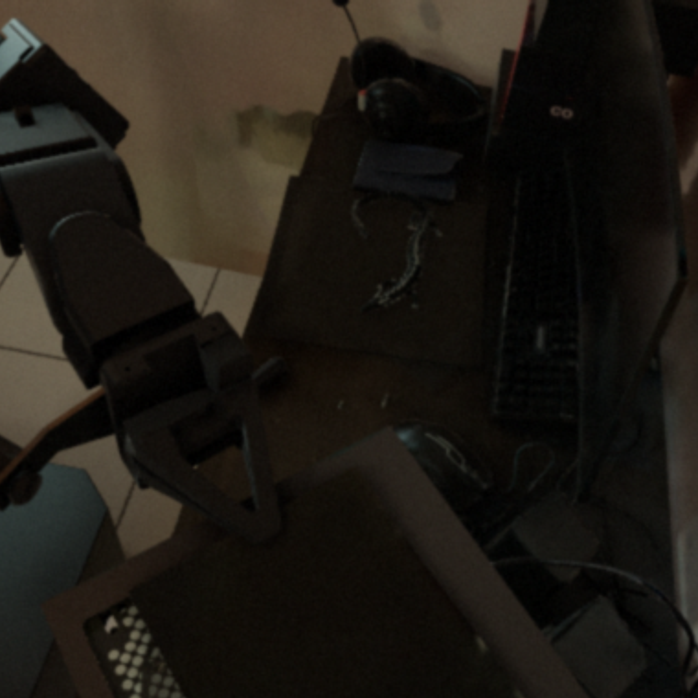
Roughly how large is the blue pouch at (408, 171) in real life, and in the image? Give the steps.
Real size ≈ 14.0 cm
Endpoints: (360, 163), (456, 180)
Size in the image = sqrt((456 - 360)^2 + (180 - 163)^2) = 97 px
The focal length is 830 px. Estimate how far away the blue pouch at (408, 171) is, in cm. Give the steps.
Depth = focal length * real size / size in the image = 830 * 14.0 / 97 = 119.8 cm
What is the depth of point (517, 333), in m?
1.027
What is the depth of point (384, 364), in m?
0.987
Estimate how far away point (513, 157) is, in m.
1.210
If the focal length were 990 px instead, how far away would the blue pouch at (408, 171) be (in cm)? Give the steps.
Depth = focal length * real size / size in the image = 990 * 14.0 / 97 = 142.9 cm
